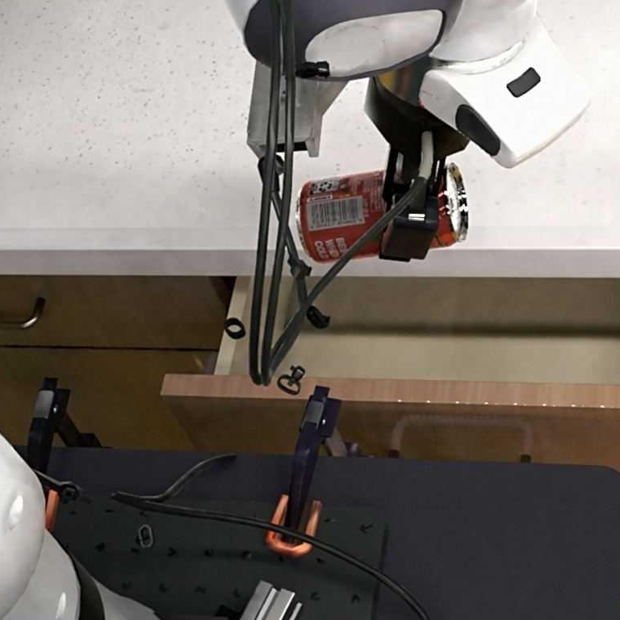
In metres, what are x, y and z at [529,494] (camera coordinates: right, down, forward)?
(0.139, 0.116, 0.989)

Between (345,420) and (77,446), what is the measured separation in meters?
0.20

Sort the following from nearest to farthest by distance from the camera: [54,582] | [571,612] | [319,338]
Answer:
[54,582], [571,612], [319,338]

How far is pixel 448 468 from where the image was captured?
3.325 feet

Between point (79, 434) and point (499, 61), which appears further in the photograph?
point (79, 434)

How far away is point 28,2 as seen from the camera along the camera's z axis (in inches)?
55.06

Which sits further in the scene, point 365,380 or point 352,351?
point 352,351

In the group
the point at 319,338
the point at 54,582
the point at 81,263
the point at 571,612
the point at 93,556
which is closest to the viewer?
the point at 54,582

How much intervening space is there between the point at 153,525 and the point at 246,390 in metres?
0.17

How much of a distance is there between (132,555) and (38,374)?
49.6cm

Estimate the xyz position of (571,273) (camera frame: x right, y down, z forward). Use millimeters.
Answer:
(190, -27, 1136)

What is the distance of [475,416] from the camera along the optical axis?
3.692 feet

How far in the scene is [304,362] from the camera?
4.305 feet

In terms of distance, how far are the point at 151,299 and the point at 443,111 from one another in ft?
1.74

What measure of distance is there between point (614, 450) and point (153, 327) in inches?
17.27

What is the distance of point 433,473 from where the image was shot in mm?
1014

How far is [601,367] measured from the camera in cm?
123.9

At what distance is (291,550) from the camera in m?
0.99

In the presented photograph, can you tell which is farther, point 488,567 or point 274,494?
point 274,494

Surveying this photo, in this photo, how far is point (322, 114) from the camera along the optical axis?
87.3 centimetres

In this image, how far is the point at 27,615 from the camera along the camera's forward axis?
2.509 feet

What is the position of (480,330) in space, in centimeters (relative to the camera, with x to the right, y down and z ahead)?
(14.0, 1.7, 128.6)

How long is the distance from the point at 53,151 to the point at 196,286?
0.16 m
